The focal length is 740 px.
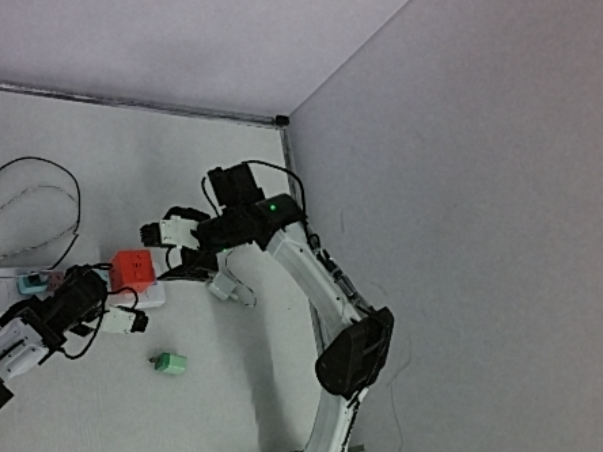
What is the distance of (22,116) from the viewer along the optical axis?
4.435 ft

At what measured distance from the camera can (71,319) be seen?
41.20 inches

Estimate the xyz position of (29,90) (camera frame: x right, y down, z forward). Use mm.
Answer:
(-514, -254, 1408)

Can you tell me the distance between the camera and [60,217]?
4.314 feet

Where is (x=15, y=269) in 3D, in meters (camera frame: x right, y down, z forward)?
(-0.472, 0.072, 1.207)

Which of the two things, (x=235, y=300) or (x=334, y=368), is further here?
(x=235, y=300)

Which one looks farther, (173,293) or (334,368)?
(173,293)

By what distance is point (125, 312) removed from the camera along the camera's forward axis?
1.169 meters

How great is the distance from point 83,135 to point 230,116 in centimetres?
35.7

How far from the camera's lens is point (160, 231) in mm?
1138

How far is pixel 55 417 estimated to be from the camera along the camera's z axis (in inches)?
46.28

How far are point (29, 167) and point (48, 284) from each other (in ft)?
0.833

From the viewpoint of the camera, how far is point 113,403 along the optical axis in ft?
4.052

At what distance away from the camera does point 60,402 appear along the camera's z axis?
3.902 feet

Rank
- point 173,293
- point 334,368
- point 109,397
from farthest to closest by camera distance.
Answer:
point 173,293, point 109,397, point 334,368

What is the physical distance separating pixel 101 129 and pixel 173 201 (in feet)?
0.629

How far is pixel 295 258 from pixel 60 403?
0.473 m

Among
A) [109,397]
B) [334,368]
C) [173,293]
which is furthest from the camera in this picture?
[173,293]

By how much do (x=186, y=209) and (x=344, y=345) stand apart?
36.2 centimetres

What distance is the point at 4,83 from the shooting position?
4.521 feet

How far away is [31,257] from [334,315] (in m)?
0.559

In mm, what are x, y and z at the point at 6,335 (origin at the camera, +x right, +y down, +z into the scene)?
(-373, 139, 916)
